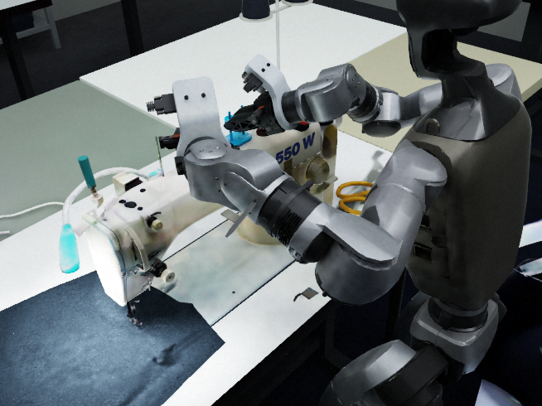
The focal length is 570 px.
Question: Which is the more faraway one, the cyan lamp at pixel [70, 267] or the orange handled scissors at pixel [359, 198]?
Answer: the orange handled scissors

Question: What's the depth of the white sewing machine at pixel [130, 217] in this frame, in mm?
Answer: 802 millimeters

Question: Estimate depth: the surface at [103, 274]. Give it in mm.
Answer: 869 millimeters

Question: how much behind the surface at [466, 344] is the surface at [61, 150]
Give it in mm.
Answer: 497 millimeters

